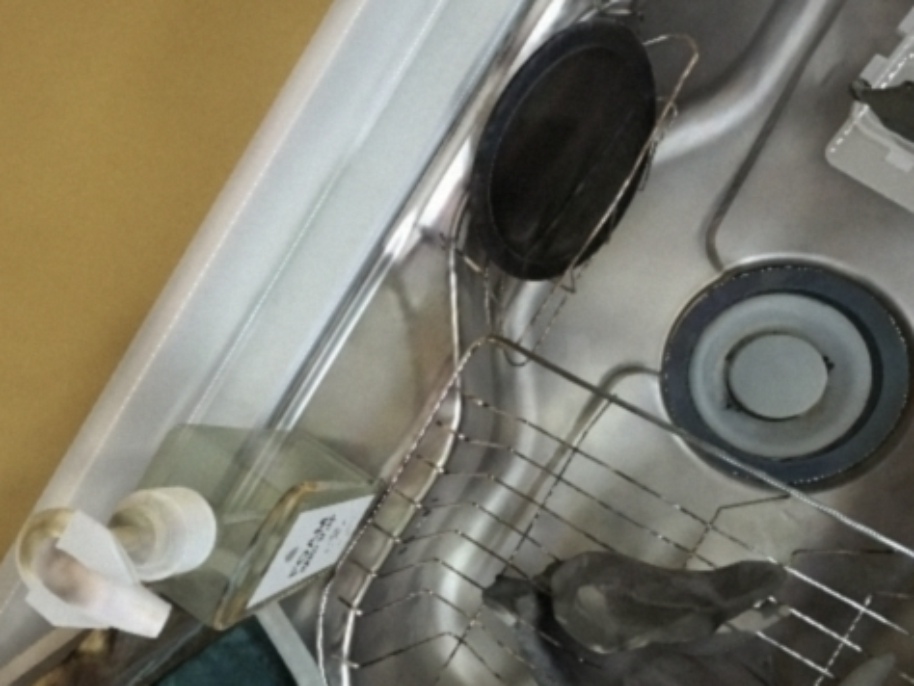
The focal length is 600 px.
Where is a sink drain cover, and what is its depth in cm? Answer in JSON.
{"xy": [805, 355], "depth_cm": 51.6}
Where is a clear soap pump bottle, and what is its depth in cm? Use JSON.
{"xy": [263, 548], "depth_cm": 23.9}
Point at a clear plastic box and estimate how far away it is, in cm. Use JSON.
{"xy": [862, 153], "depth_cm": 45.6}
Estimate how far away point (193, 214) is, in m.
0.315
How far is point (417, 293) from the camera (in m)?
0.376
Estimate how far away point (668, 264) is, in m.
0.527
